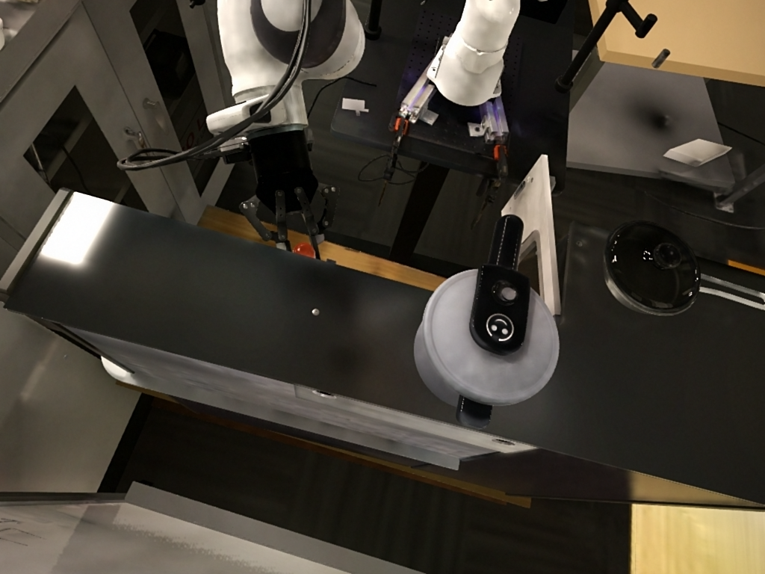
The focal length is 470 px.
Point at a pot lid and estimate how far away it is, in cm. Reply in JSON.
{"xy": [628, 252], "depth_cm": 54.6}
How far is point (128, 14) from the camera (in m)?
1.061
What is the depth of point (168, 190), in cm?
147.5
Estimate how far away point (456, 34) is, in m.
1.020
